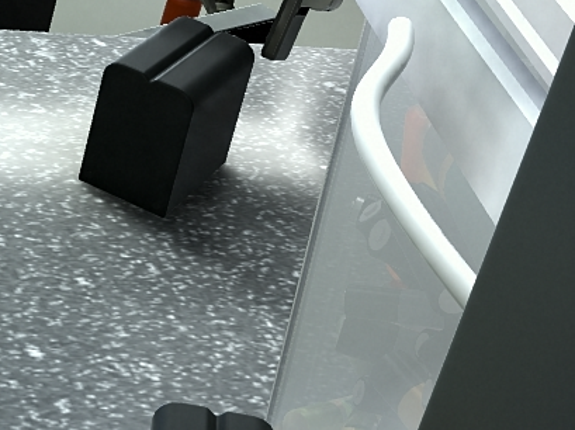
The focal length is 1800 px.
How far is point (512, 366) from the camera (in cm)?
17.5
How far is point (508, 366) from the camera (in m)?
0.18
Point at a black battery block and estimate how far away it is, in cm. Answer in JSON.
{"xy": [139, 162], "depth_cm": 75.6}
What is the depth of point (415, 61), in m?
0.46
